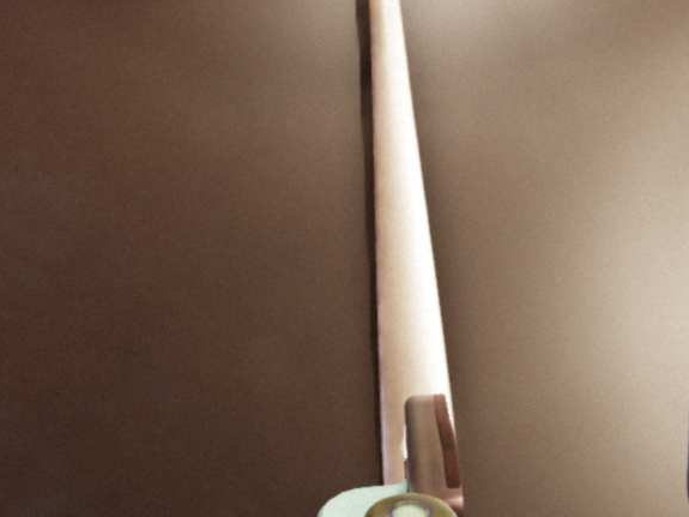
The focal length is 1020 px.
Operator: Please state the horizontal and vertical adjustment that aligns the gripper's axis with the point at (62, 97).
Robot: left 12.1 cm; up 3.9 cm
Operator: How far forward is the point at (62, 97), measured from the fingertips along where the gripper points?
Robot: approximately 13.8 cm
